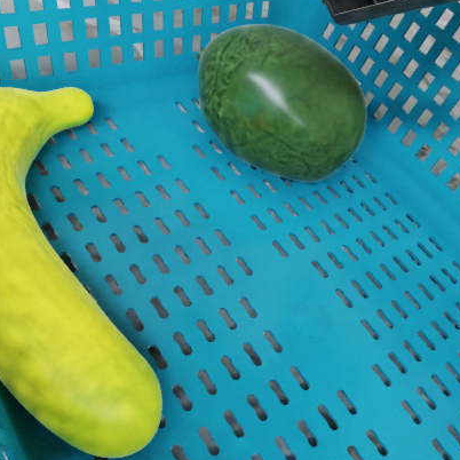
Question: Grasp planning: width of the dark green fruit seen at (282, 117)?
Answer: 76 millimeters

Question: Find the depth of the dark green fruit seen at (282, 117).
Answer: 203 millimeters

